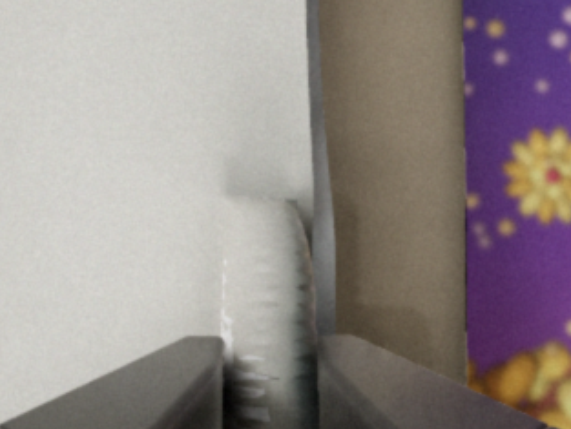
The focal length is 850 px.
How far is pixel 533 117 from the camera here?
0.439 feet

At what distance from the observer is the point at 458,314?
133 mm

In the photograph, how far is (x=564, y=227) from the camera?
0.13 metres

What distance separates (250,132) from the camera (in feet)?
0.32

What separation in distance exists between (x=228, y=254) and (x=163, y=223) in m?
0.01

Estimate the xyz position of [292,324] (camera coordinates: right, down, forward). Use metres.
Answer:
(0.001, 0.010, 0.081)

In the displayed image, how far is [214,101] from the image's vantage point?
100 millimetres

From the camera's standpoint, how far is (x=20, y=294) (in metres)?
0.11

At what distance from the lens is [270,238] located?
8.4cm

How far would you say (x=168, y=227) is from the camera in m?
0.10

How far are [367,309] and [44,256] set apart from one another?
0.171 ft

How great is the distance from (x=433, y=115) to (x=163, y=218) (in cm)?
5.6

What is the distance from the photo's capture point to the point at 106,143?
4.09 inches

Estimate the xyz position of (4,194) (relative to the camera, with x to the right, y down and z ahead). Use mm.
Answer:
(-36, -3, 108)

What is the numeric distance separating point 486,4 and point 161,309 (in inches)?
2.95

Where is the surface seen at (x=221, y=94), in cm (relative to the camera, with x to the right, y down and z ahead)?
(-0.8, -1.4, 10.1)
